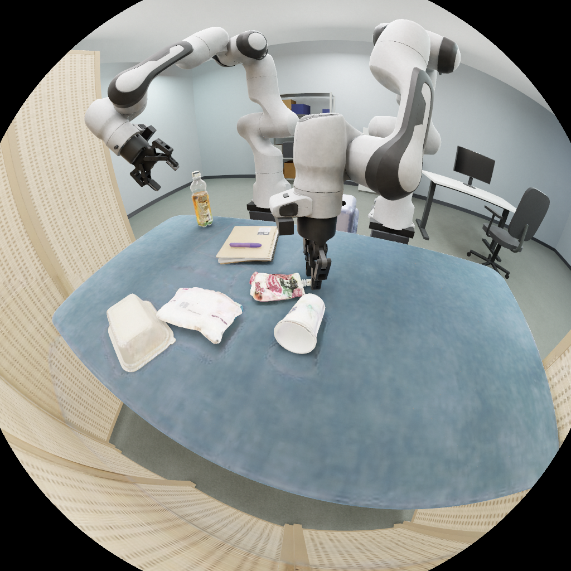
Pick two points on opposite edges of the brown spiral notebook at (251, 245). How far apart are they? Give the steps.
Actual size ≈ 15.7 cm
Edges: (223, 245), (276, 245)
Apparent size = 276 − 223 = 53 px
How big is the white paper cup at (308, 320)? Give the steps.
Actual size ≈ 10.8 cm
Edges: (285, 348), (324, 303)
Apparent size = √((324 − 285)² + (348 − 303)²) = 60 px
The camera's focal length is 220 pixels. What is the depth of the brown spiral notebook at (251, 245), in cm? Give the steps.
Depth = focal length × actual size ÷ apparent size = 220 × 15.7 ÷ 53 = 65.2 cm
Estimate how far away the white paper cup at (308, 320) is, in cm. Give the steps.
Depth = focal length × actual size ÷ apparent size = 220 × 10.8 ÷ 60 = 39.6 cm
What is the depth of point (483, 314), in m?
0.401
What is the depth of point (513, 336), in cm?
33.4
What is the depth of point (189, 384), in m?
0.319
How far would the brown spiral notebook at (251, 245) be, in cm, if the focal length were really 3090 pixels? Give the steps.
Depth = focal length × actual size ÷ apparent size = 3090 × 15.7 ÷ 53 = 915.3 cm
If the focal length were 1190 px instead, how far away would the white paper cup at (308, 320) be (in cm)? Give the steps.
Depth = focal length × actual size ÷ apparent size = 1190 × 10.8 ÷ 60 = 214.2 cm
